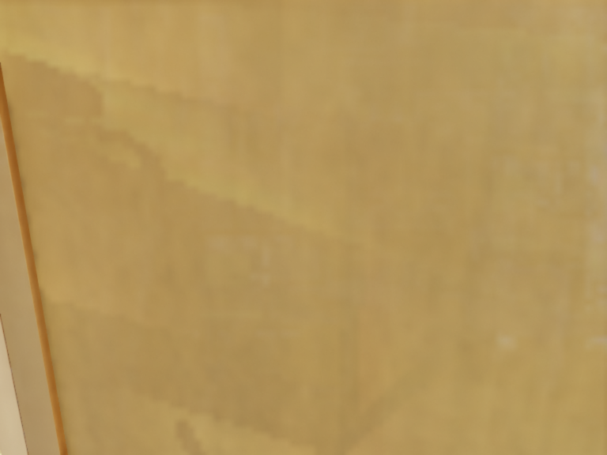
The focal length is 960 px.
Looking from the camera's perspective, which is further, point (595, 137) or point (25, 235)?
point (25, 235)

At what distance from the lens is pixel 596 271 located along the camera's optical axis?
2.091ft

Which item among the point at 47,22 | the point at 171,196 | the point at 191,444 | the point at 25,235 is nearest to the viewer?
the point at 47,22

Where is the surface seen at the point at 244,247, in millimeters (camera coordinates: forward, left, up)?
(717, 44, -15)

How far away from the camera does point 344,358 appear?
742 millimetres

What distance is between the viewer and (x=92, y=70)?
2.228 ft

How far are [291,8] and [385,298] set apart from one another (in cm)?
22.4

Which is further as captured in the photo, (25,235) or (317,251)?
(25,235)

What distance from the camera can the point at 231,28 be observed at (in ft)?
2.064

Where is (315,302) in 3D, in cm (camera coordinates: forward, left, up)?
(72.3, -0.9, -5.7)

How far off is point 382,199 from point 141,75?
0.189 m

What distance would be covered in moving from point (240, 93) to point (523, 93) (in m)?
0.189

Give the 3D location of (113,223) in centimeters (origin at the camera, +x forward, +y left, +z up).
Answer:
(74.5, 14.8, 0.3)

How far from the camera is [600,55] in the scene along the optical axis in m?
0.565

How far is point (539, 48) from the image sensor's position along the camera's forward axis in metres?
0.574

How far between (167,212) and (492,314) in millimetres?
252

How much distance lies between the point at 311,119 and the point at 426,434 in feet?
0.908

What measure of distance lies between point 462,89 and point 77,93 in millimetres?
279

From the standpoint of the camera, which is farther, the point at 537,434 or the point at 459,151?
the point at 537,434

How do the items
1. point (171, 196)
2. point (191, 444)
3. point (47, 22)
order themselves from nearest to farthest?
1. point (47, 22)
2. point (171, 196)
3. point (191, 444)

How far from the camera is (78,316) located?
80.8cm

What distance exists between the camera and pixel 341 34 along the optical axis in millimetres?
608

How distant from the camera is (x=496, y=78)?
0.591 meters
